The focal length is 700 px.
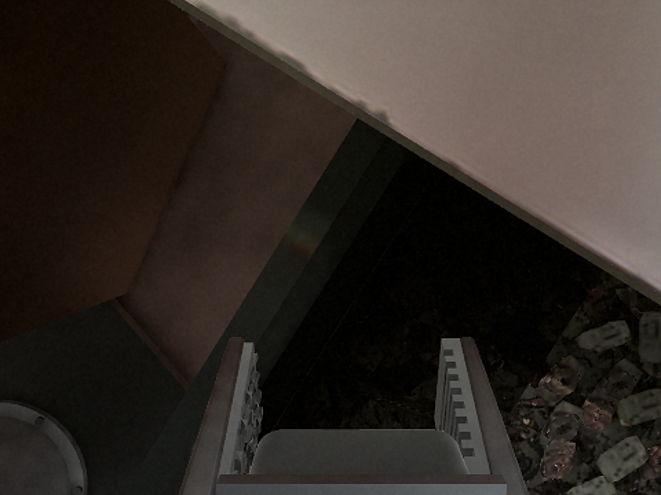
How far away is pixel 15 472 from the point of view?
781mm

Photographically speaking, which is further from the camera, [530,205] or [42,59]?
[42,59]

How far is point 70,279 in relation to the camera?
68.5 cm

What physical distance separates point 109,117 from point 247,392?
20.00 inches

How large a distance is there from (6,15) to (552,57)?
0.34 meters

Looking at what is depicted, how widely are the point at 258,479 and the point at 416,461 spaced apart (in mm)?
17

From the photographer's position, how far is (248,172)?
91.1 cm

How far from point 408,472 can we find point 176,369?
894 millimetres

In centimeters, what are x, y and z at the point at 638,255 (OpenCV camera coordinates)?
(7.2, 0.2, 16.1)

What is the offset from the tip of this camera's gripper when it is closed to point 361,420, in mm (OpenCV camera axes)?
(17, 93, 338)

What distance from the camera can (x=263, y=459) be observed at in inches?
2.92

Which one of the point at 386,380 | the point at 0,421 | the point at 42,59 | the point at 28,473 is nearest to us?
the point at 42,59

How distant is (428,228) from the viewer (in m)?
0.52

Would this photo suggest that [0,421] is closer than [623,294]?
No

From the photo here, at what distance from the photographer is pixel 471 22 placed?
0.16m

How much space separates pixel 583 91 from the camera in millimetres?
159

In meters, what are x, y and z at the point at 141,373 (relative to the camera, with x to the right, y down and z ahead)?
(-0.239, 0.159, 0.885)

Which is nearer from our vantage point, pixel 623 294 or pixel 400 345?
pixel 623 294

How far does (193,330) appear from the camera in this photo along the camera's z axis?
3.033 feet

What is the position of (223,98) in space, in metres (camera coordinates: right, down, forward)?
(-0.138, -0.194, 0.906)

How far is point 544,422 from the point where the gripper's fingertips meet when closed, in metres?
0.30

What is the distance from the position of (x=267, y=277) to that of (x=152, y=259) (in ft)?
2.06

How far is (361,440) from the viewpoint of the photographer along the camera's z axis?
0.258 ft

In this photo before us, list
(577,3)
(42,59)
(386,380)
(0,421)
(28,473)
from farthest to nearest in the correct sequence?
1. (0,421)
2. (28,473)
3. (386,380)
4. (42,59)
5. (577,3)

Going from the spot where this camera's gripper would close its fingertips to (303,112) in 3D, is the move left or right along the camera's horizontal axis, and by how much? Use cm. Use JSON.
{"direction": "left", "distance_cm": 4.0}

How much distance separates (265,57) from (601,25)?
0.08 metres

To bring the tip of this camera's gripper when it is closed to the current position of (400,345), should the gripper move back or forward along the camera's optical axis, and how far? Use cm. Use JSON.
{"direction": "forward", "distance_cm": 33.9}
